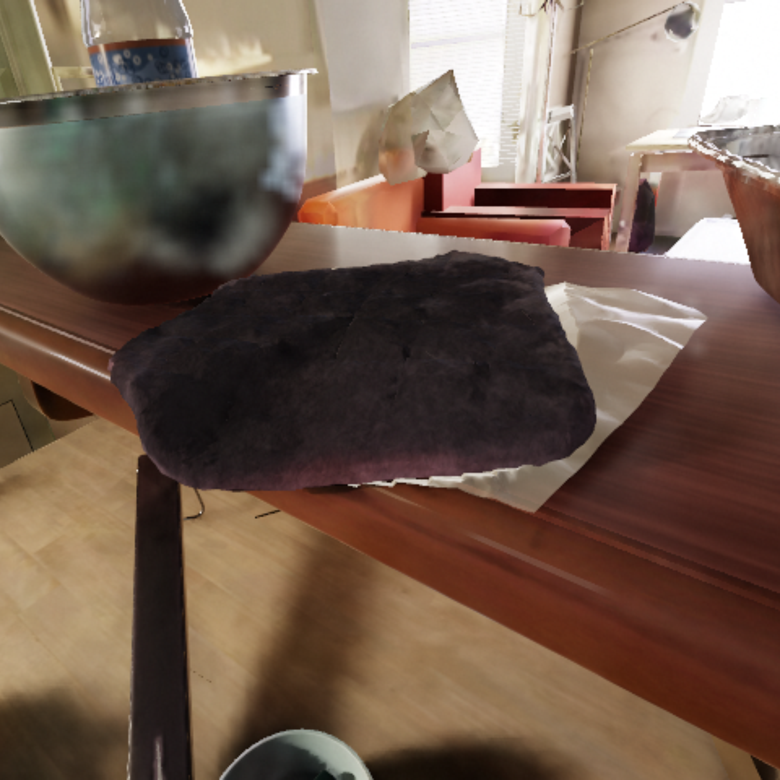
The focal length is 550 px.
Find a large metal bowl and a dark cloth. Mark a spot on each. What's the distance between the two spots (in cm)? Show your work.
Large metal bowl: pixel (137, 153), depth ~ 25.1 cm
Dark cloth: pixel (278, 342), depth ~ 22.9 cm
Gap in the image plane ~ 10.9 cm
Depth gap = 25.1 - 22.9 = 2.2 cm
Straight-line distance = sqrt(gap in the image plane**2 + depth gap**2) = sqrt(10.9**2 + 2.2**2) = 11.1 cm
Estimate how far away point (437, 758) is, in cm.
24.8
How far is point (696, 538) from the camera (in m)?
0.140
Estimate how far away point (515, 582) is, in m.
0.155
